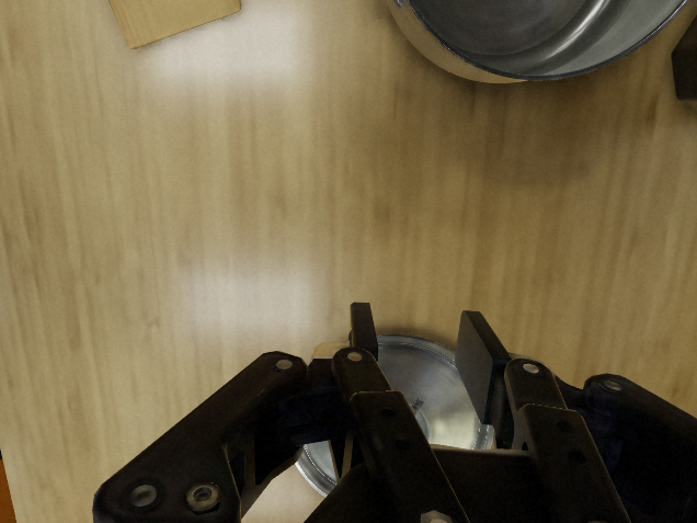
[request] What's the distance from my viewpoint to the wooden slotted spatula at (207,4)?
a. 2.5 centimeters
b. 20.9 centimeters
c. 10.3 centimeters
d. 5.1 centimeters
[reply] b.
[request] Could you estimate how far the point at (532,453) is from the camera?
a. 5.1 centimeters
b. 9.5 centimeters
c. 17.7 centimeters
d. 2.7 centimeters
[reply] b.
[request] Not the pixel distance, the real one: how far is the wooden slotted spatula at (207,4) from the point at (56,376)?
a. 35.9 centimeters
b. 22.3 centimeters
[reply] b.
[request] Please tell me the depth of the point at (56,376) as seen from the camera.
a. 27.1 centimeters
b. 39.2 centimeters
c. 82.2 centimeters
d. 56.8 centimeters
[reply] a.
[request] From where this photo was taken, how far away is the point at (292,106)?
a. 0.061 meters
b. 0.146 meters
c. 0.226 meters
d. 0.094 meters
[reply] c.
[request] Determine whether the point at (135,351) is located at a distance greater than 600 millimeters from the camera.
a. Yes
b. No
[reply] b.
